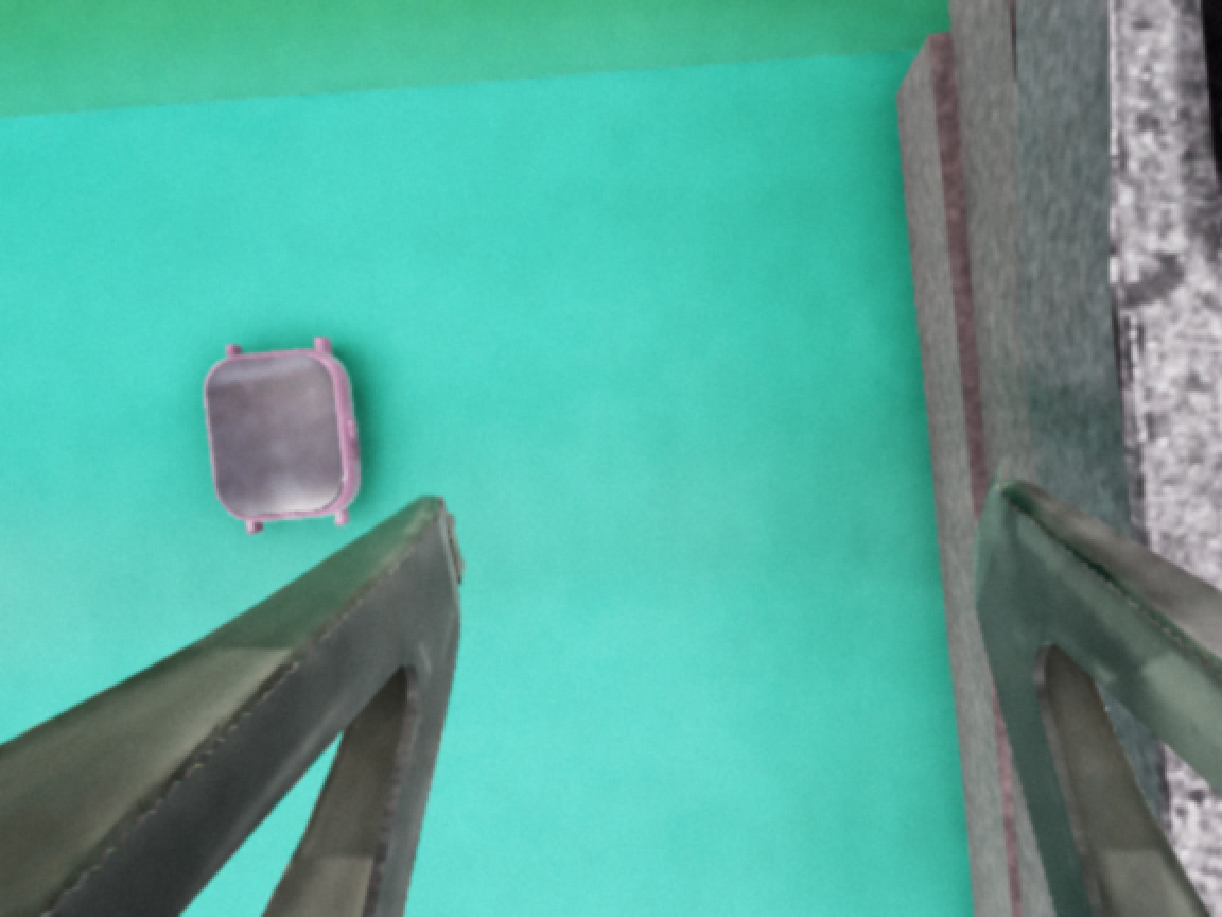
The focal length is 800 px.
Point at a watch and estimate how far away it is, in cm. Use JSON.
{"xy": [272, 453], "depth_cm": 21.0}
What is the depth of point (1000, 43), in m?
0.155
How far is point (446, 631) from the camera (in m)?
0.088
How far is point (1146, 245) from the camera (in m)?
0.116
